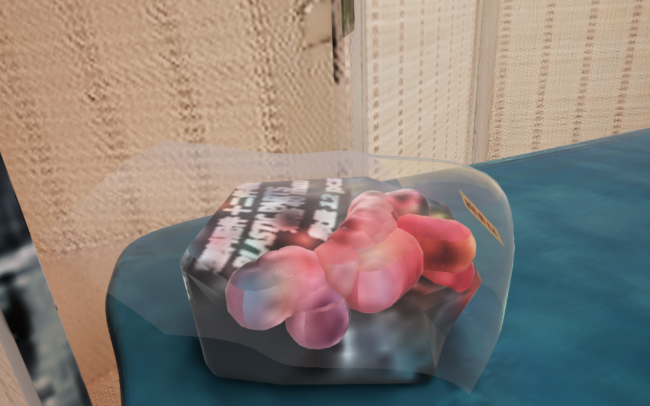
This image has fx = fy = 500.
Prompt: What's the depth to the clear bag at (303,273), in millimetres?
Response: I'd say 148 mm.

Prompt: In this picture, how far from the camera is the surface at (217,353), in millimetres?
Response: Approximately 175 mm.

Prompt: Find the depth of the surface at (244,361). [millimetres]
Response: 173 mm or so.

